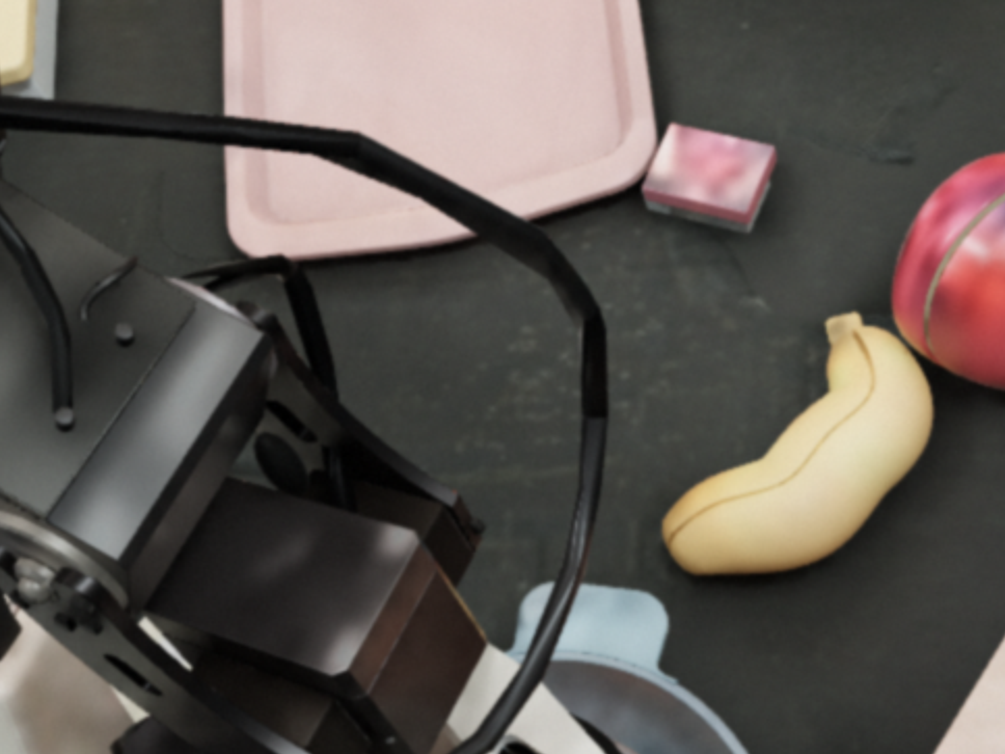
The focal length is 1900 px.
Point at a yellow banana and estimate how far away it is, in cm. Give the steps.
Position in the image: (860, 422)
Opposite edges: (720, 573), (907, 348)
Size in pixels = sqrt((907 - 720)**2 + (573 - 348)**2) = 293 px
Physical size ~ 8.3 cm
Distance = focal length * physical size / size in pixels = 1900 * 8.3 / 293 = 53.8 cm
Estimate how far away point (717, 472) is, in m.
0.567
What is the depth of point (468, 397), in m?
0.601
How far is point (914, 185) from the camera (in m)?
0.597
